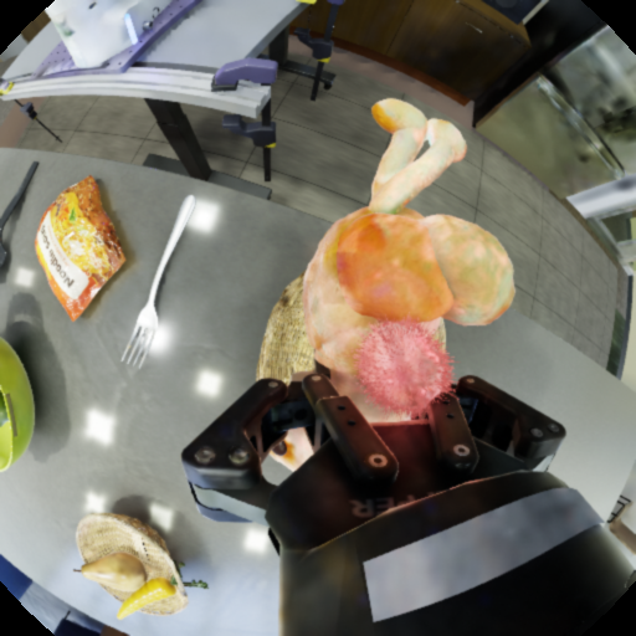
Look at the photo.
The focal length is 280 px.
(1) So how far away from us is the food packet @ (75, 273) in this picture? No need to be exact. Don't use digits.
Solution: twenty-three centimetres
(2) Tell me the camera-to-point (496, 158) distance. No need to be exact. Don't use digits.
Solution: one hundred forty centimetres
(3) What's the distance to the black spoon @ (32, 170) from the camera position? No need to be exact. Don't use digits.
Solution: twenty-three centimetres
